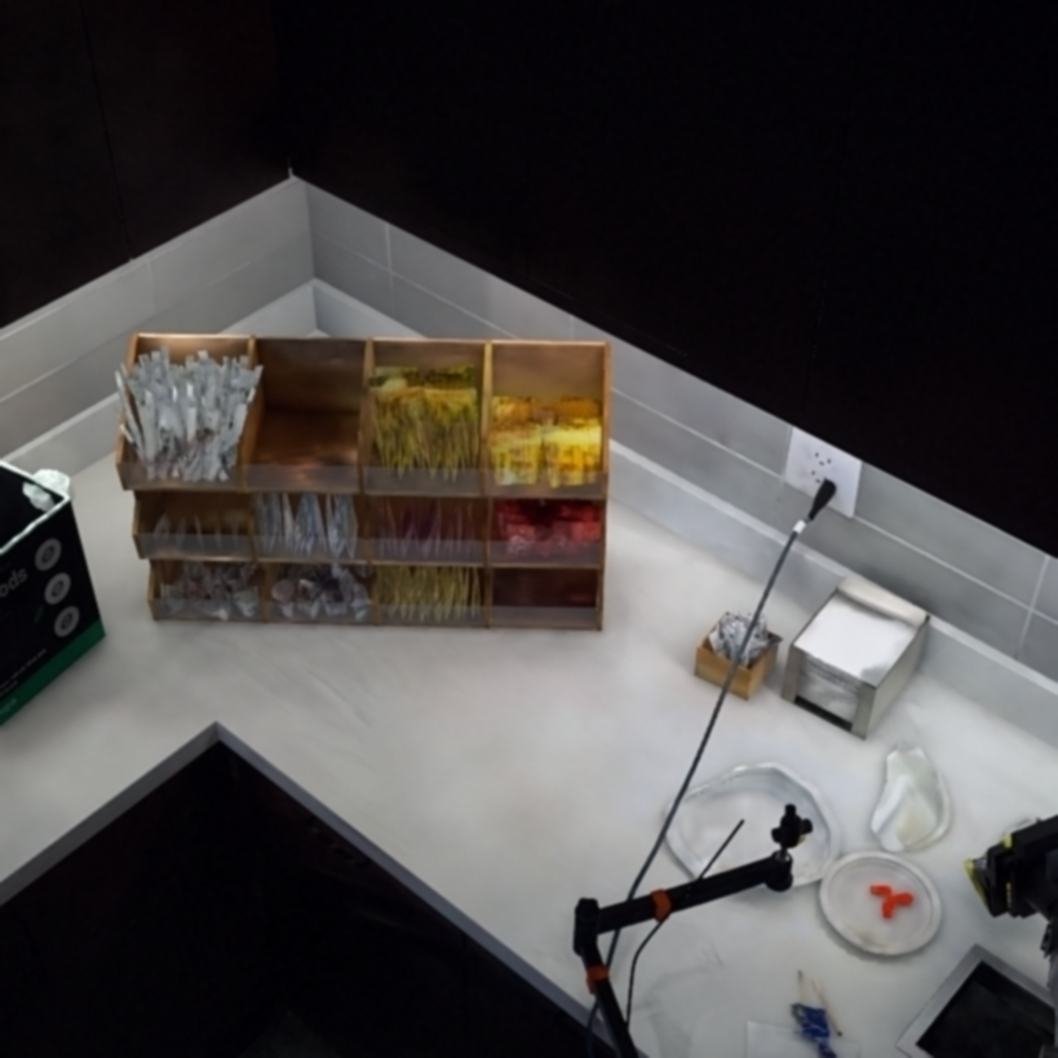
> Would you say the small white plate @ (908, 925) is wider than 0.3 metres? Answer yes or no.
no
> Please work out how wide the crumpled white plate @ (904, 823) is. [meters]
I'd estimate 0.09 metres.
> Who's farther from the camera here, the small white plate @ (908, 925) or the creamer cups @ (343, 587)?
Probably the creamer cups.
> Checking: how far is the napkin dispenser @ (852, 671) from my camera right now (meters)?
Close to 2.18 metres.
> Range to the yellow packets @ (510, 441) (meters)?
Around 2.16 metres.
